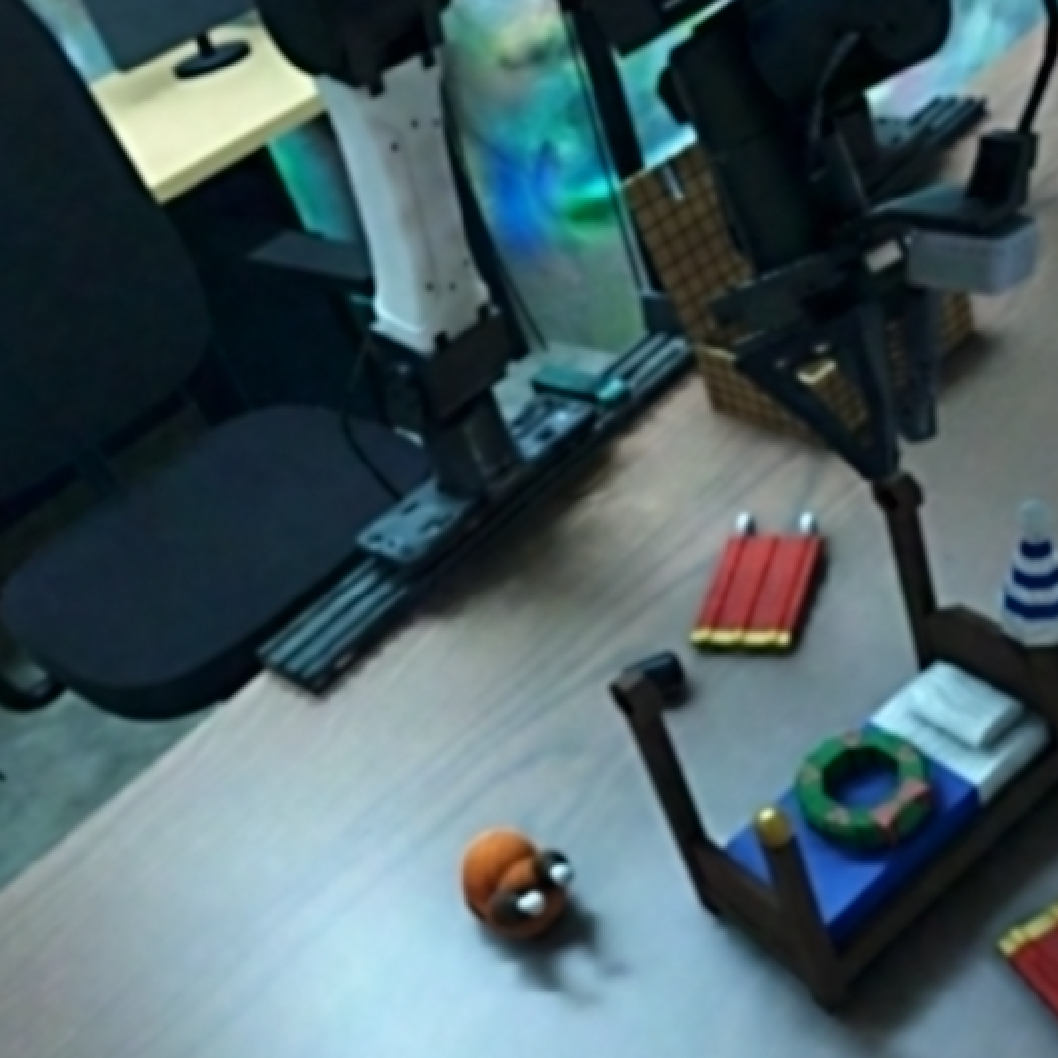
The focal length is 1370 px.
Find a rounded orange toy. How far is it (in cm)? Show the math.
Position in the image: (499, 878)
Opposite edges: (462, 862), (561, 907)
Size in the image = sqrt((561 - 462)**2 + (907 - 862)**2) = 109 px
Physical size ~ 5.7 cm
Distance from the camera = focal length * physical size / size in the image = 1370 * 5.7 / 109 = 71.6 cm
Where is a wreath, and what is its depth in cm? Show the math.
Position in the image: (872, 824)
Opposite edges: (793, 788), (932, 788)
Size in the image = 932 - 793 = 139 px
Physical size ~ 6.7 cm
Distance from the camera = focal length * physical size / size in the image = 1370 * 6.7 / 139 = 66.0 cm
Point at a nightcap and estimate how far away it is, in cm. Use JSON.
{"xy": [1033, 586], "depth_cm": 62.2}
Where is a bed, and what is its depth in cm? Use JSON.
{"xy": [1007, 723], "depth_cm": 68.3}
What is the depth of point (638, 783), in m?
0.781
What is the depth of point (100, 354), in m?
1.732
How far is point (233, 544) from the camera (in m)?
1.619
